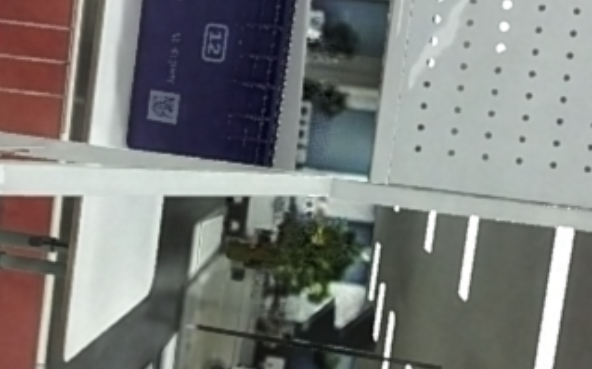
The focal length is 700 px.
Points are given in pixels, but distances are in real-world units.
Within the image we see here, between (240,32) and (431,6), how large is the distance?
0.895m

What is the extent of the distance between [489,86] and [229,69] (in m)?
0.915

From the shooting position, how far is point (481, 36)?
514mm

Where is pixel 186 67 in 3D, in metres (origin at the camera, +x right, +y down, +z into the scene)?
(-0.221, -0.236, 1.384)

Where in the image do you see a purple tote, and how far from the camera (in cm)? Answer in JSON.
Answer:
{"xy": [190, 78], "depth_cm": 138.4}

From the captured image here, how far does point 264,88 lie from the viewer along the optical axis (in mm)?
1371

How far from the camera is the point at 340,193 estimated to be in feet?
1.725

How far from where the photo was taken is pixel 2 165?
305mm

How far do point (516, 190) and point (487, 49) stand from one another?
0.347 ft

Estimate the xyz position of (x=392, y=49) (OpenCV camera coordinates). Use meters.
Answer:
(0.070, -0.100, 0.515)

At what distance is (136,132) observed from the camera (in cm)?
140.1

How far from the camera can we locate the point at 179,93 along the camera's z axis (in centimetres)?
138.8

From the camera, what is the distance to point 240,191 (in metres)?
0.439

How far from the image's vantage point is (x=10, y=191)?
309mm

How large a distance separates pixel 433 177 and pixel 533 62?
0.360 ft
